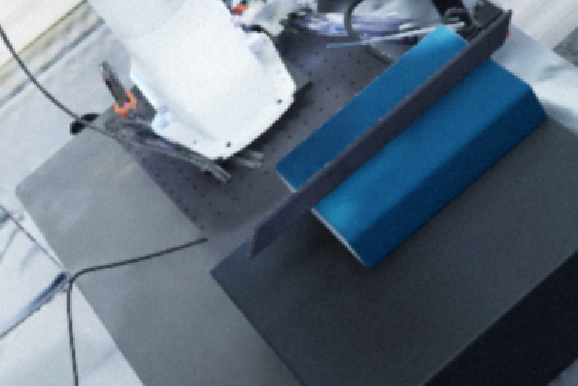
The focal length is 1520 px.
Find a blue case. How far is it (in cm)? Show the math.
Pixel: (435, 148)
Edge pixels: (340, 240), (525, 82)
Size in the image = sqrt((525 - 340)^2 + (240 - 82)^2) = 243 px
Real size ≈ 23.3 cm
Distance = focal length * real size / size in the image = 1520 * 23.3 / 243 = 145.7 cm
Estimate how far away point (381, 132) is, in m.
1.477
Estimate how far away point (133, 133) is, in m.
2.000
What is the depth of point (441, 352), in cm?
135.3
